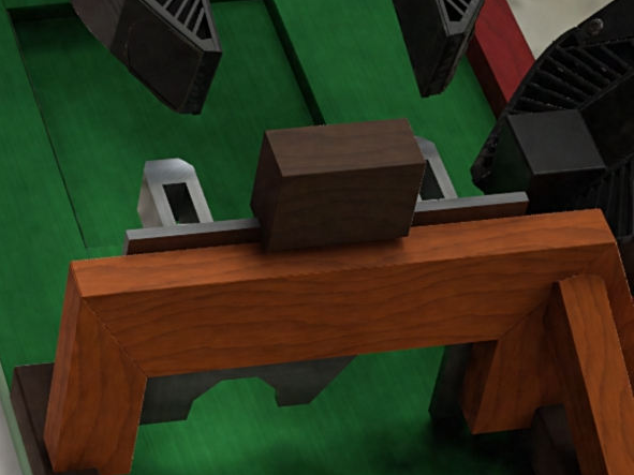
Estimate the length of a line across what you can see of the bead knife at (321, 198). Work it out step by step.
Real size ≈ 2.8 cm
Opposite edges: (315, 126), (326, 244)
Size in the image = √((326 − 315)² + (244 − 126)²) = 119 px
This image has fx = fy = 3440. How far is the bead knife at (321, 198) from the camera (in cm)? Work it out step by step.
Depth = focal length × real size / size in the image = 3440 × 2.8 / 119 = 80.9 cm
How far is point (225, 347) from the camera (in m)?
0.79
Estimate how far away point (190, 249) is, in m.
0.78
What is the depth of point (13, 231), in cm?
88.2
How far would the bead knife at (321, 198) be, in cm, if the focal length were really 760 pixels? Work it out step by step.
Depth = focal length × real size / size in the image = 760 × 2.8 / 119 = 17.9 cm
